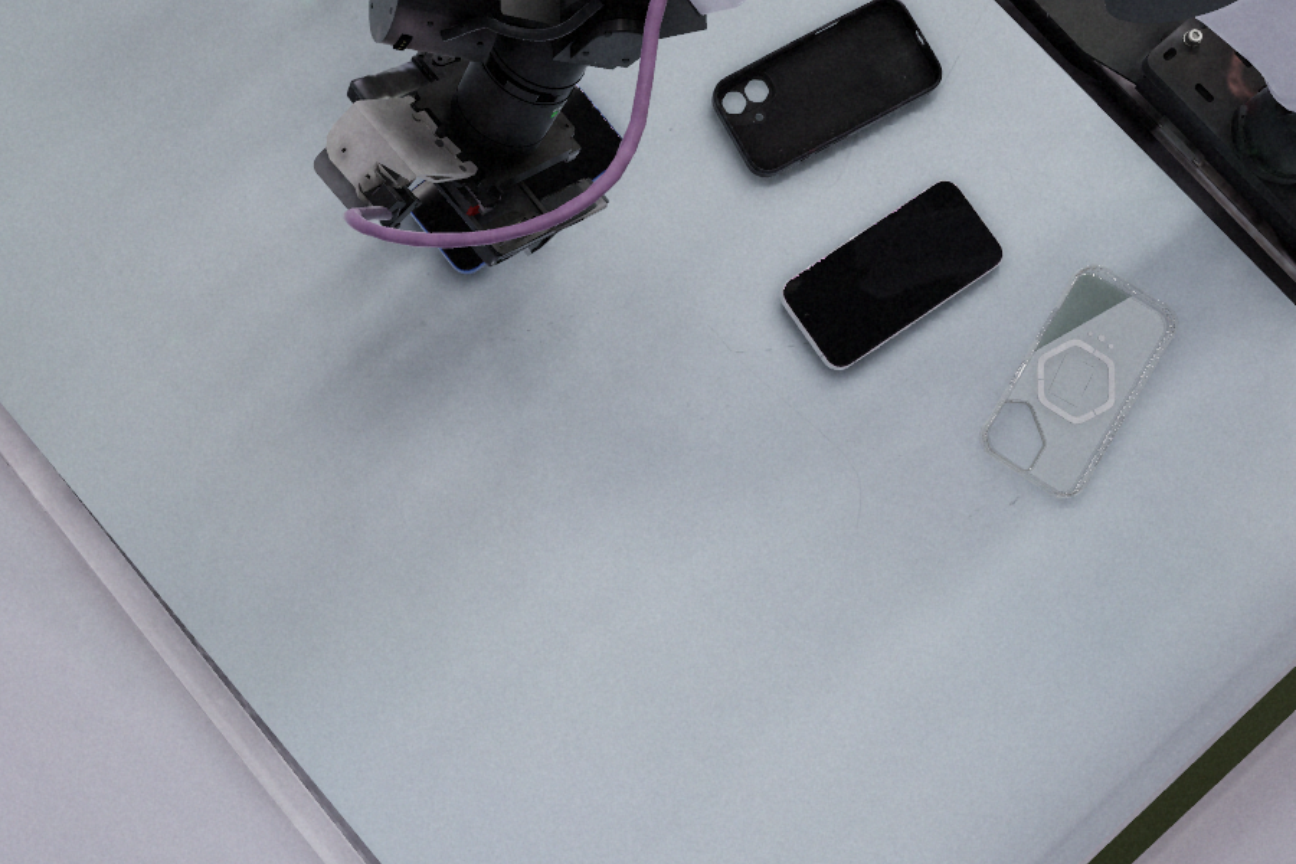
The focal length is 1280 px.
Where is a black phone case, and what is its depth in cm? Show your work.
Location: (815, 105)
Edges: (730, 136), (923, 34)
Size in pixels = √((923 − 730)² + (136 − 34)²) = 218 px
Physical size ≈ 15.5 cm
Depth = focal length × physical size / size in pixels = 1280 × 15.5 / 218 = 91.0 cm
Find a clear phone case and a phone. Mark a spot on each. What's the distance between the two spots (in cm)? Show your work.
Clear phone case: pixel (1109, 331), depth ≈ 86.4 cm
Phone: pixel (943, 259), depth ≈ 86.6 cm
Gap across the image ≈ 12.2 cm
Depth gap = 86.6 − 86.4 = 0.2 cm
Straight-line distance = √(gap across the image² + depth gap²) = √(12.2² + 0.2²) = 12.2 cm
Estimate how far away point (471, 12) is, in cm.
63.9
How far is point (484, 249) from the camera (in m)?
0.732
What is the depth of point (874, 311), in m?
0.859
